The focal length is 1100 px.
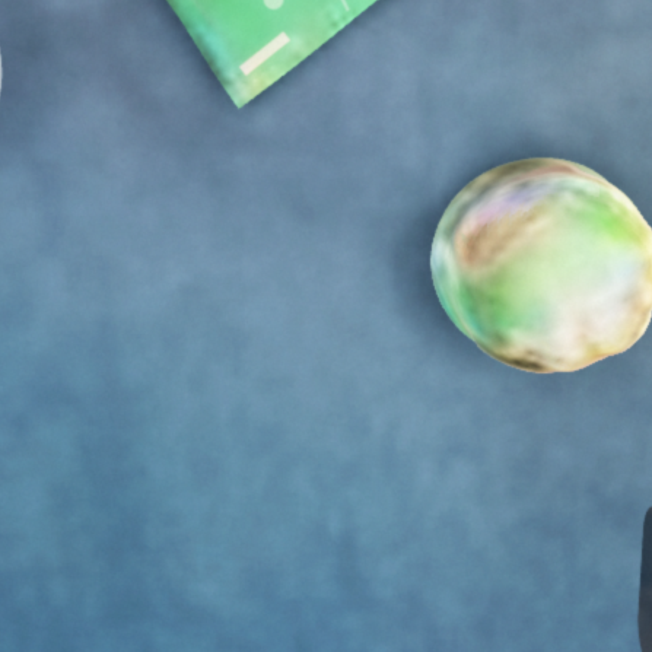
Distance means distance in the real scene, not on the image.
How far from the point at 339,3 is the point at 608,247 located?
0.339 feet

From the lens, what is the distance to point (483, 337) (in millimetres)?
306

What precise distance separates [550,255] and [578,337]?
0.078ft

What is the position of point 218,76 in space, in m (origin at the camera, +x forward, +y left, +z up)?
(0.318, 0.031, 0.072)

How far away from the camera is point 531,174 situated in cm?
31.1

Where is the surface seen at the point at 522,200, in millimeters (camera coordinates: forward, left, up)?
(293, -52, 33)

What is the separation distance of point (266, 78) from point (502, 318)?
3.85 inches

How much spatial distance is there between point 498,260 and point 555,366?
34mm

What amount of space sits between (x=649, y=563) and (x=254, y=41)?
21.5 cm

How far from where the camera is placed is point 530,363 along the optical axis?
303mm

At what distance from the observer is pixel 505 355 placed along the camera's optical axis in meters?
0.304

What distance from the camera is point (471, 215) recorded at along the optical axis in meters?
0.305

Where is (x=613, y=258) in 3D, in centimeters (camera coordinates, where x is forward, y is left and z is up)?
(28.9, -7.5, 1.8)

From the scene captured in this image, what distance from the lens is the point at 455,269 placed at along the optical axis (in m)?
0.307

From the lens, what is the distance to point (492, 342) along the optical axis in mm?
303

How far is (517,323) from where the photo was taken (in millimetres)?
294

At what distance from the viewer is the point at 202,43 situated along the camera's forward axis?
31.5cm
